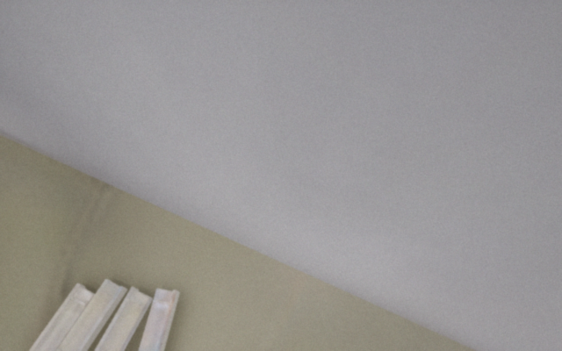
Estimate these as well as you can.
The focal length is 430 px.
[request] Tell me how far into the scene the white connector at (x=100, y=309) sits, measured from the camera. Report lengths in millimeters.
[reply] 146 millimetres
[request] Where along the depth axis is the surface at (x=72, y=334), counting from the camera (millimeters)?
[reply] 143 millimetres
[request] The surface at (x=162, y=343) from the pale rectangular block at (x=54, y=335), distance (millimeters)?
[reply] 37 millimetres
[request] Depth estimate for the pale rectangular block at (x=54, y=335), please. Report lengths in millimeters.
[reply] 143 millimetres
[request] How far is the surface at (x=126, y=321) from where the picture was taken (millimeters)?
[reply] 145 millimetres
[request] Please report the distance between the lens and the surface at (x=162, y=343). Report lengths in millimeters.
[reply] 141 millimetres
